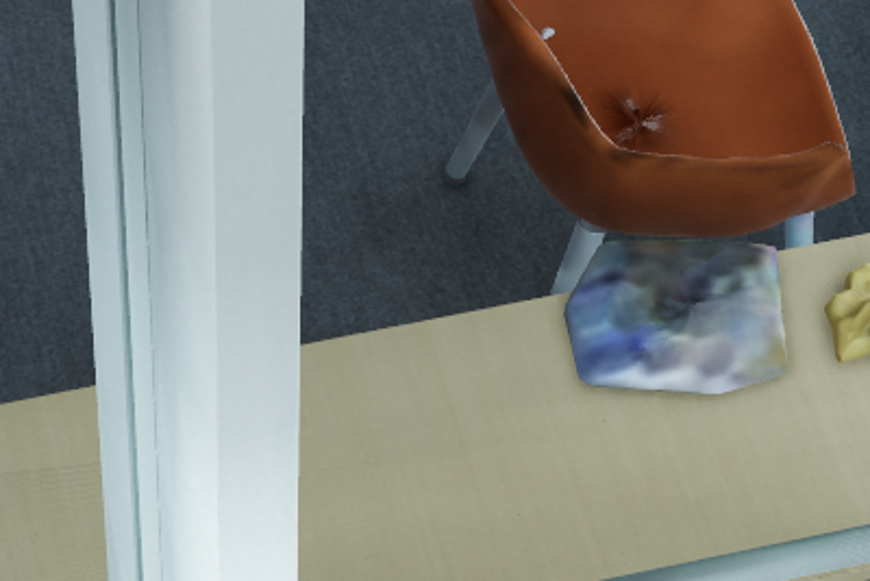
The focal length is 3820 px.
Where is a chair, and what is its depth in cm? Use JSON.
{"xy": [679, 77], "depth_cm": 515.8}
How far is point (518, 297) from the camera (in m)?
5.366
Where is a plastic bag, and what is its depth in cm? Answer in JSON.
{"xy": [660, 318], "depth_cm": 447.9}
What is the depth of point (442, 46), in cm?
560.9
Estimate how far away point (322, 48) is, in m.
5.581
